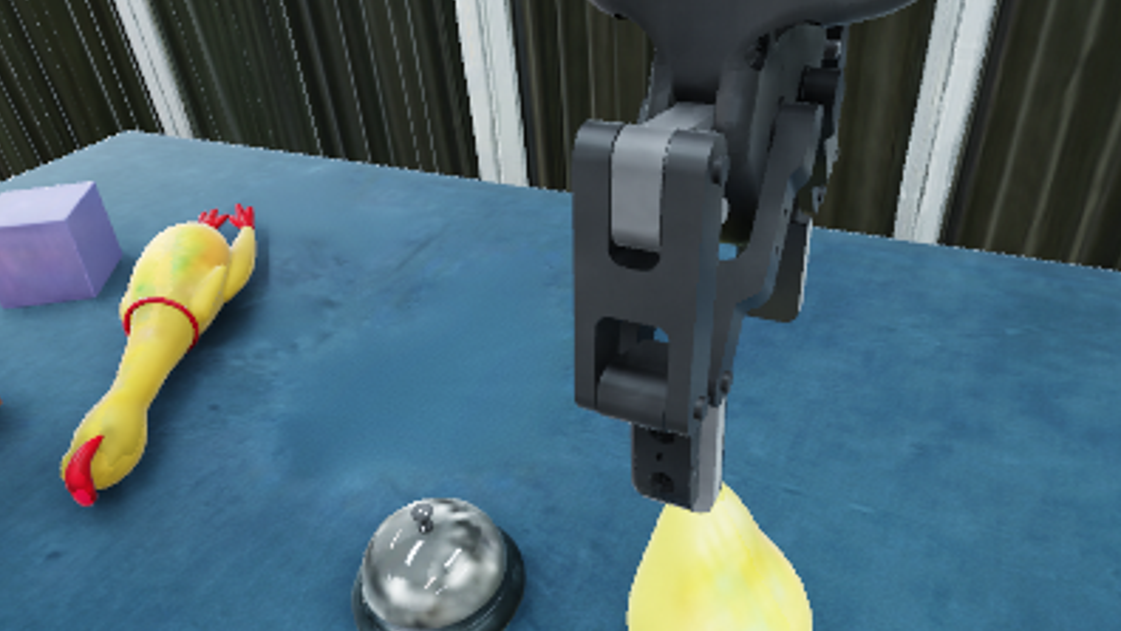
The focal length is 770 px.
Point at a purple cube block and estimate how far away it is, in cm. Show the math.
Location: (32, 264)
Opposite edges: (35, 189), (49, 302)
Size in pixels = sqrt((49 - 35)**2 + (302 - 189)**2) = 114 px
Real size ~ 9.2 cm
Depth = focal length * real size / size in pixels = 770 * 9.2 / 114 = 62.1 cm
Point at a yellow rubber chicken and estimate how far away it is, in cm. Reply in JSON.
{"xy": [182, 292], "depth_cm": 52.2}
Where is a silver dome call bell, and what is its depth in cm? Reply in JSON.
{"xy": [460, 604], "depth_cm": 33.1}
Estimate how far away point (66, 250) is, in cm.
59.0
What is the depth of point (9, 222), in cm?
57.8
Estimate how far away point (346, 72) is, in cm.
100.7
